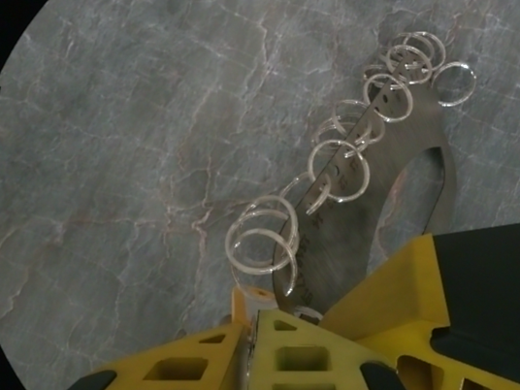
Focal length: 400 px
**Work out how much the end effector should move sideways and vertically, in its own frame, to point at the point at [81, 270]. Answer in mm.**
Left: 92 mm, then down: 45 mm.

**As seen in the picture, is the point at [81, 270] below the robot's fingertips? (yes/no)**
No.

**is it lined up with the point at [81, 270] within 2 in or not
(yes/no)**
No.

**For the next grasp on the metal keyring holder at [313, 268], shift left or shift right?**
Right.

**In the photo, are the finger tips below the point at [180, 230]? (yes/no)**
Yes.

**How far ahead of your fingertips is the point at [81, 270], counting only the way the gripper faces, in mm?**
87 mm.

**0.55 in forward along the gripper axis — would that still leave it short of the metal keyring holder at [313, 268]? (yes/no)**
Yes.

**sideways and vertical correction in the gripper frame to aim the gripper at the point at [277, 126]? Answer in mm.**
Right: 5 mm, then up: 19 mm.

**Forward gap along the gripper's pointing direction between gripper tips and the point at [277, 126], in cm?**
12.0 cm.

